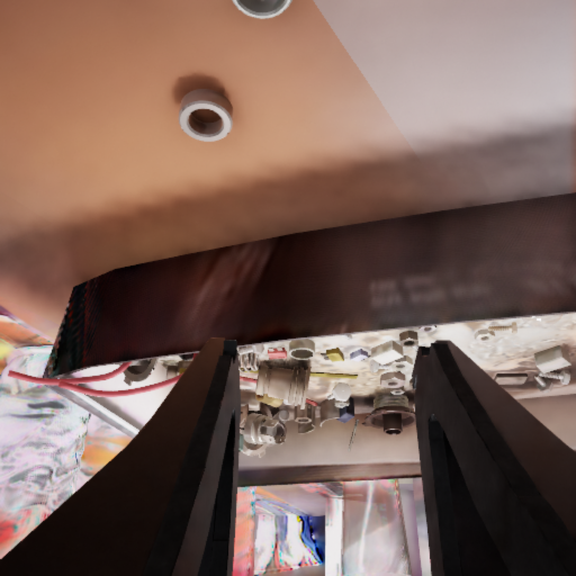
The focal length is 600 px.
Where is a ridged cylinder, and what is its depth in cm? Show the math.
Location: (294, 387)
Endpoints: (257, 380), (308, 388)
Span in pixels = √((308 - 257)² + (388 - 380)²) = 52 px
Physical span ≈ 3.4 cm
Depth = focal length · physical span / span in pixels = 600 · 3.4 / 52 = 39.2 cm
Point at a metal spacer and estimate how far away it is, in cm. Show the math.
Location: (224, 110)
Endpoints: (179, 115), (232, 115)
Span in pixels = 232 - 179 = 53 px
Physical span ≈ 1.9 cm
Depth = focal length · physical span / span in pixels = 600 · 1.9 / 53 = 21.5 cm
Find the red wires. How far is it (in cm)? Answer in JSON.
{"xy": [63, 384], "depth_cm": 27.6}
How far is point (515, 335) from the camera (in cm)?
36.9
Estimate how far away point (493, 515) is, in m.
0.069
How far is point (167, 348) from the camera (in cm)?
27.4
